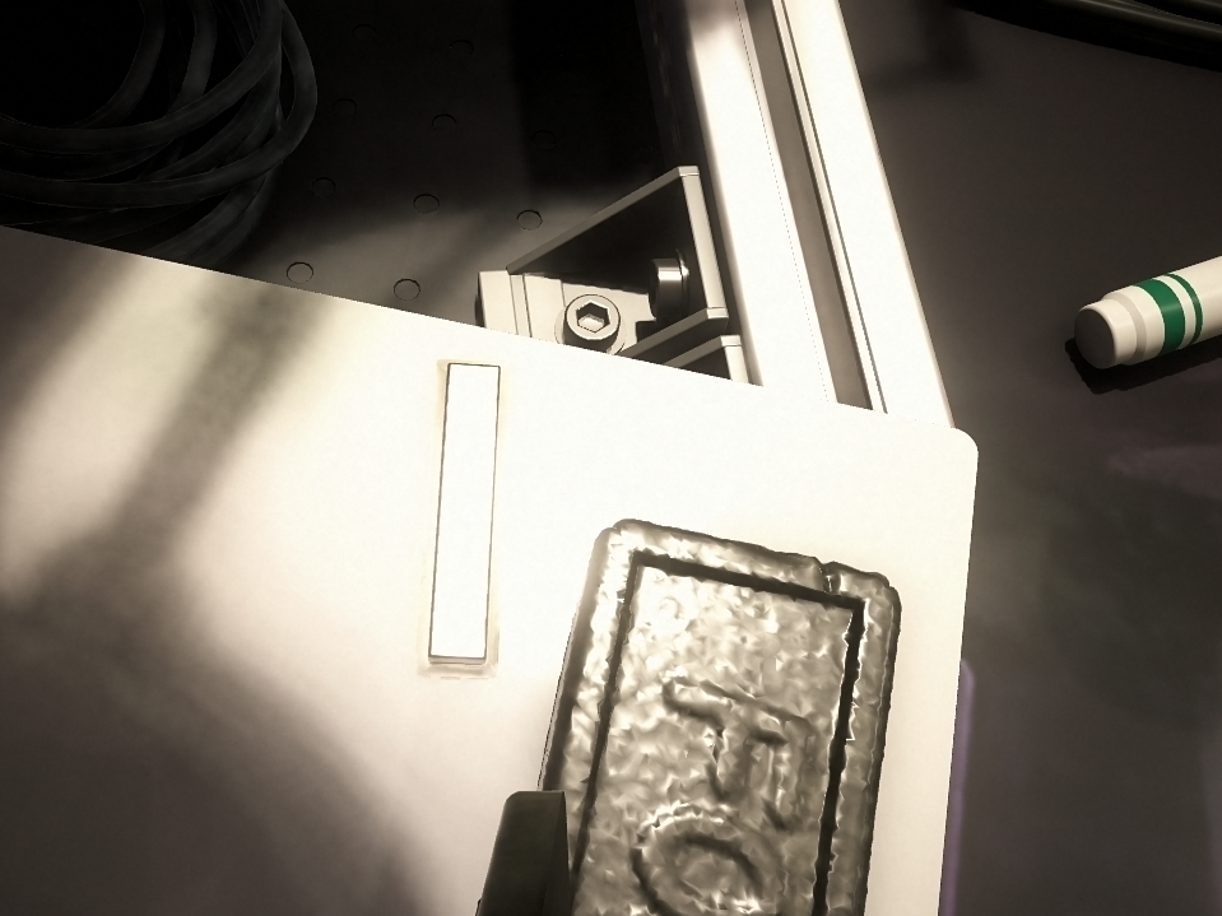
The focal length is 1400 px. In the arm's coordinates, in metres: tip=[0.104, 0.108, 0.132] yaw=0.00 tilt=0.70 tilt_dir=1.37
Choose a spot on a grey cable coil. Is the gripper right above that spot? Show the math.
Grey cable coil: at (93, 209)
Spot straight below the gripper: (850, 884)
Offset right in the picture ≈ -0.144 m
Offset up in the picture ≈ 0.149 m
Picture right, in the arm's axes = (cos(yaw), sin(yaw)) = (cos(0.00), sin(0.00)) = (1.000, 0.000)
Picture up, in the arm's axes = (-sin(yaw), cos(yaw)) = (0.000, 1.000)
Move = offset right × picture right + offset up × picture up = -0.144 × (1.000, 0.000) + 0.149 × (0.000, 1.000) = (-0.144, 0.149) m
New position = tip + move = (0.104, 0.108) + (-0.144, 0.149) = (-0.040, 0.257) m
Length of the move = √((-0.144)² + 0.149²) = 0.207 m
Lined up (within 0.02 m)? 0.207 ≥ 0.02, so no
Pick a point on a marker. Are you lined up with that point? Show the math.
Marker: at (1166, 312)
Spot straight below the gripper: (850, 884)
Offset right in the picture ≈ 0.104 m
Offset up in the picture ≈ 0.149 m
Picture right, in the arm's axes = (cos(yaw), sin(yaw)) = (cos(0.00), sin(0.00)) = (1.000, 0.000)
Picture up, in the arm's axes = (-sin(yaw), cos(yaw)) = (0.000, 1.000)
Move = offset right × picture right + offset up × picture up = 0.104 × (1.000, 0.000) + 0.149 × (0.000, 1.000) = (0.104, 0.149) m
New position = tip + move = (0.104, 0.108) + (0.104, 0.149) = (0.208, 0.257) m
Length of the move = √(0.104² + 0.149²) = 0.182 m
Lined up (within 0.02 m)? 0.182 ≥ 0.02, so no
